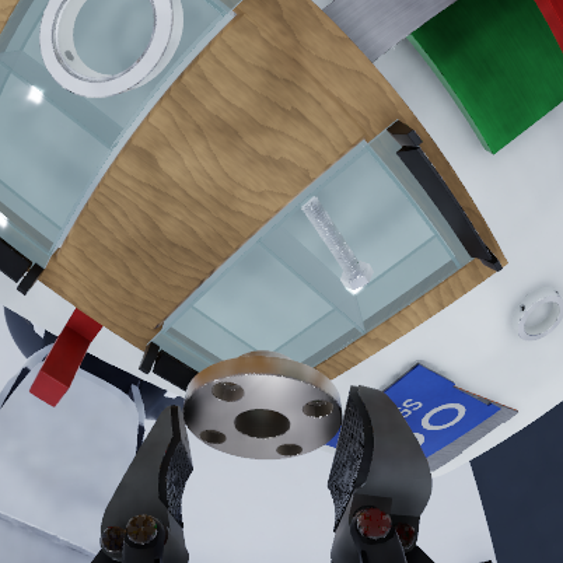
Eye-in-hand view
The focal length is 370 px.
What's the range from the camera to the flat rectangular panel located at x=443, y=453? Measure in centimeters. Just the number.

37.0

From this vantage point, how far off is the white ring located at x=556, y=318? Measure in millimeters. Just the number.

239

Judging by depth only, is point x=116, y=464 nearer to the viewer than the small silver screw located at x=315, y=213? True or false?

false

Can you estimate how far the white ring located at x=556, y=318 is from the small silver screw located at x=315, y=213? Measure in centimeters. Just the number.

23.8

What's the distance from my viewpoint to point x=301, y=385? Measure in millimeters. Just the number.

105

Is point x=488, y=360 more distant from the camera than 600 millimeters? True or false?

false

